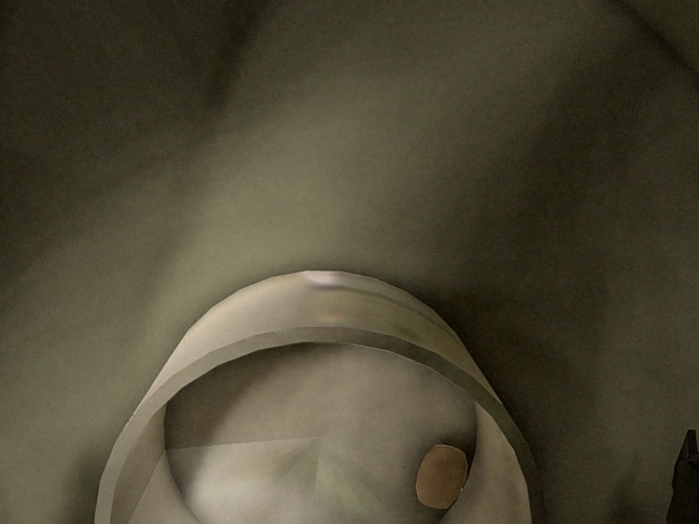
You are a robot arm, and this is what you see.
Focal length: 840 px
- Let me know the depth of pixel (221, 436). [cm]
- 10.5 cm
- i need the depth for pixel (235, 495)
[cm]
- 10.7 cm
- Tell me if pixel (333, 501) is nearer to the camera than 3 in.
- no
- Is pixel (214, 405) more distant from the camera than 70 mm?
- yes
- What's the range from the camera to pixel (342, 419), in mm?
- 105 mm
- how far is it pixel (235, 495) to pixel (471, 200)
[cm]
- 4.7 cm
